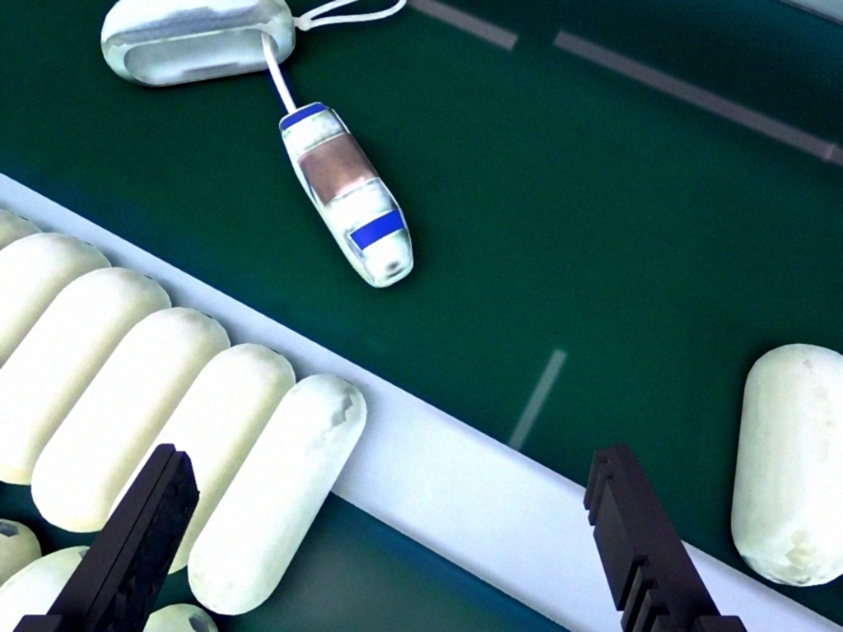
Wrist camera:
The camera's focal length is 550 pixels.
The left/right gap between the gripper fingers and point (x=679, y=36) measures 5.9 in right.
Along the gripper's pointing direction, point (x=613, y=83) lies ahead of the fingertips by 9.3 in.
Lining my fingers up with point (x=31, y=428) takes a sideways move of 5.3 in left.
Ignoring sideways offset, point (x=679, y=36) is ahead of the fingertips along the gripper's axis by 10.3 in.
To line the gripper up with point (x=613, y=83), it needs to move 4.3 in right.
